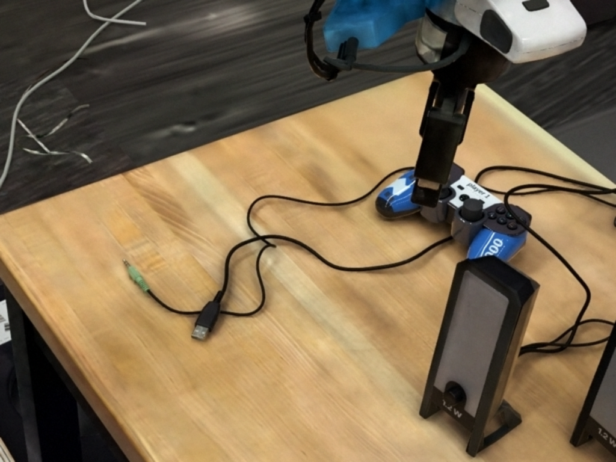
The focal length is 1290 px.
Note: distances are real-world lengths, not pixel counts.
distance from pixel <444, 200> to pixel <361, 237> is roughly 0.1 meters
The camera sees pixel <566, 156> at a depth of 1.4 meters.
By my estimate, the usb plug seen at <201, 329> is 1.2 meters from the camera.
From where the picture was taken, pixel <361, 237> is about 1.3 meters away.
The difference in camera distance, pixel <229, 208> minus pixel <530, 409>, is 0.2 meters.
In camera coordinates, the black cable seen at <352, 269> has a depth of 1.2 meters.
